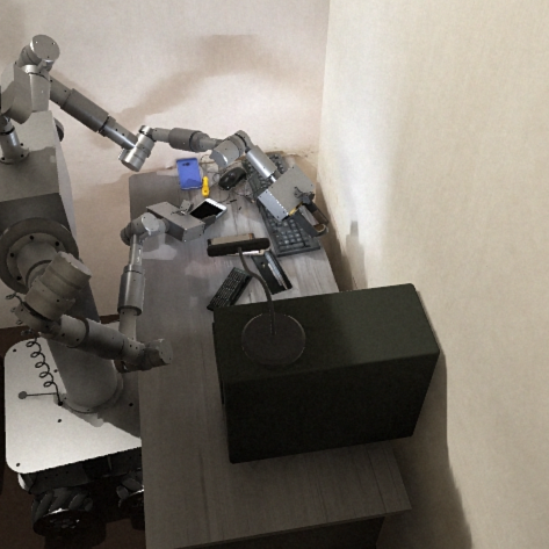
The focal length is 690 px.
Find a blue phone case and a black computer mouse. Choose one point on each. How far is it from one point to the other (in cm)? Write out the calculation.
Blue phone case: pixel (187, 175), depth ~ 220.0 cm
Black computer mouse: pixel (233, 175), depth ~ 215.2 cm
Offset in the image plane ~ 15.1 cm
Depth offset = 220.0 - 215.2 = 4.8 cm
Distance = sqrt(offset in the image plane**2 + depth offset**2) = sqrt(15.1**2 + 4.8**2) = 15.8 cm
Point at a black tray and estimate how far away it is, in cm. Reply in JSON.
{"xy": [273, 283], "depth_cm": 190.5}
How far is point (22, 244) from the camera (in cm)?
139.7
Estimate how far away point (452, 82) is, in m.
1.17
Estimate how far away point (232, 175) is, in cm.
215.1
